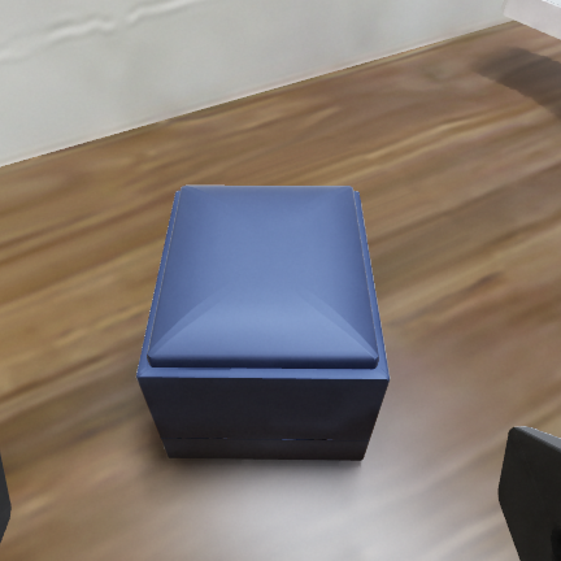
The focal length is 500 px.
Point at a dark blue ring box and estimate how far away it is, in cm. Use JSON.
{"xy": [221, 372], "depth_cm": 11.4}
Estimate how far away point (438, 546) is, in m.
0.134
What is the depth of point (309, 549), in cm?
13.3
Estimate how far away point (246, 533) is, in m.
0.136
